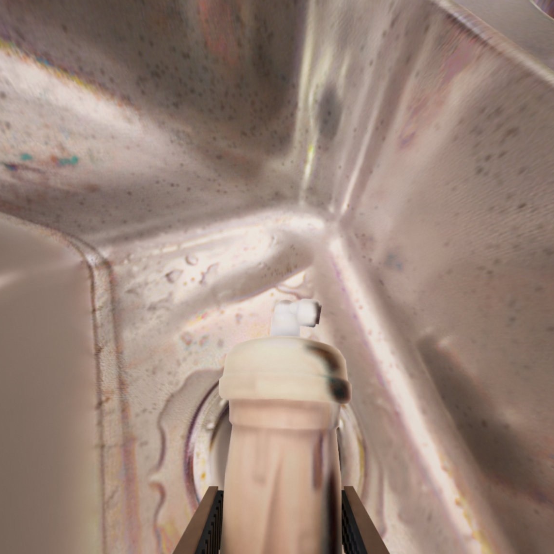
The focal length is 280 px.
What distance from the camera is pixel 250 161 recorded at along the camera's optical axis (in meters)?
0.214

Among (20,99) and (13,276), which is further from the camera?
(13,276)

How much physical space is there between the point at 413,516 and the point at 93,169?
286 mm

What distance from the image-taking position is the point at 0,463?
173mm

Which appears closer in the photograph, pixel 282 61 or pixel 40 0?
pixel 40 0

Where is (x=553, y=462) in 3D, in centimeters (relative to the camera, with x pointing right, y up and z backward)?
(10.4, -7.0, -10.4)

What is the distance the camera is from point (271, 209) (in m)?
0.249

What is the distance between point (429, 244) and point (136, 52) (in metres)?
0.176

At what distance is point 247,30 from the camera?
0.480 ft

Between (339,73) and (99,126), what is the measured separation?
0.140m

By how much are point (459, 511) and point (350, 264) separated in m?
0.158

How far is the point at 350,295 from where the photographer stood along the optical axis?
0.215 m

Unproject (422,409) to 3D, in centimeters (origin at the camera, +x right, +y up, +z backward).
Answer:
(8.9, -8.1, -17.1)

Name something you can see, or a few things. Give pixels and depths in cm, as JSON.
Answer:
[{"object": "cream cylinder", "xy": [303, 388], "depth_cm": 10.8}]

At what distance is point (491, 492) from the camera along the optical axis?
0.453 feet

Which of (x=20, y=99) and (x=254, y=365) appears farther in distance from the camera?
(x=20, y=99)

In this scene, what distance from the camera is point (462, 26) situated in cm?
9.8

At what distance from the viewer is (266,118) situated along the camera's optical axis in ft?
0.613
